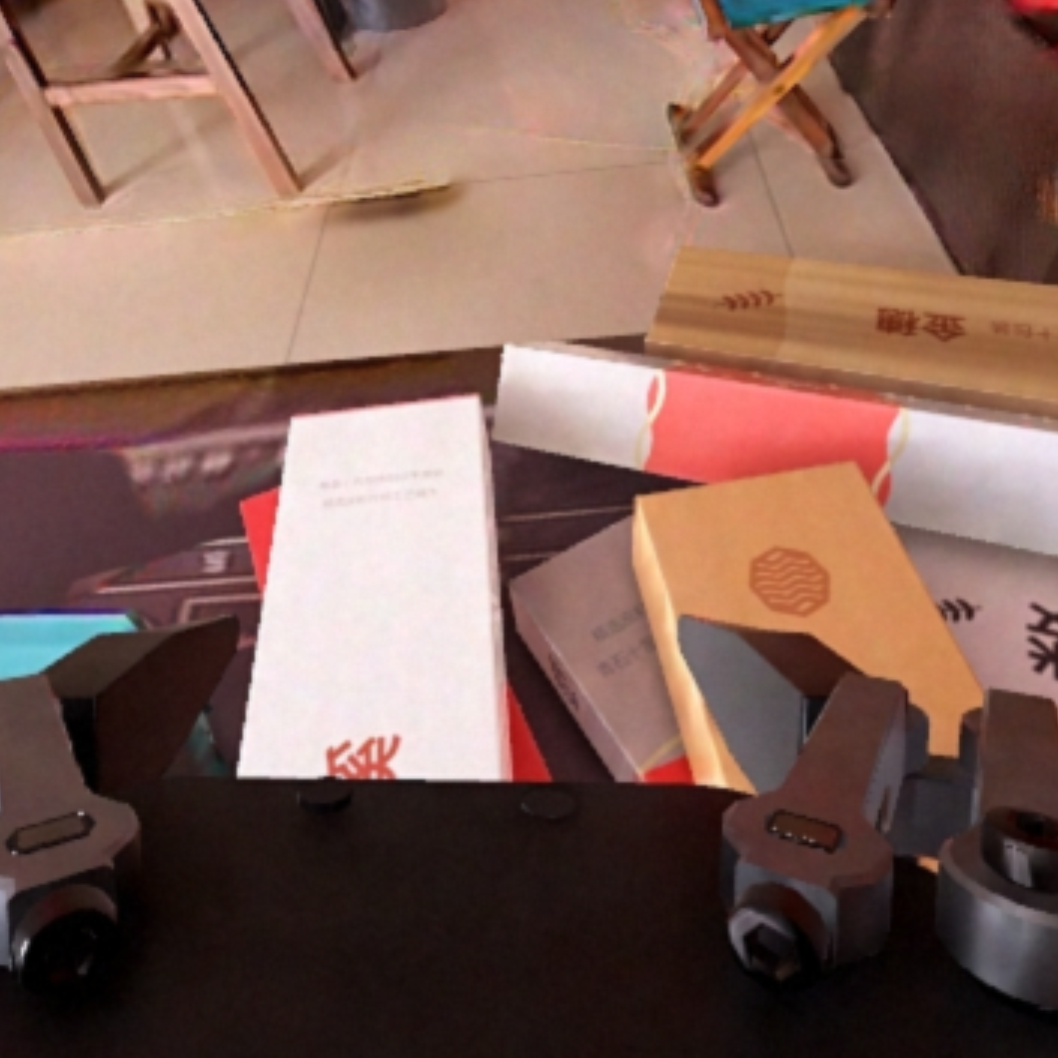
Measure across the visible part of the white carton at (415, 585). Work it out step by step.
Actual span ≈ 9.2 cm
Edges: (267, 584), (500, 587)
Span in pixels = √((500 - 267)² + (587 - 584)²) = 233 px
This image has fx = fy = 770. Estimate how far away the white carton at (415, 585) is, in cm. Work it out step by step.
Distance from the camera = focal length × actual span / span in pixels = 770 × 9.2 / 233 = 30.4 cm
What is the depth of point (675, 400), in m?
0.348
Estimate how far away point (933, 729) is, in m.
0.237
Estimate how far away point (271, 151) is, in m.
1.473
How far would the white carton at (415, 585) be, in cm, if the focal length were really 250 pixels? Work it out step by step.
Distance from the camera = focal length × actual span / span in pixels = 250 × 9.2 / 233 = 9.9 cm
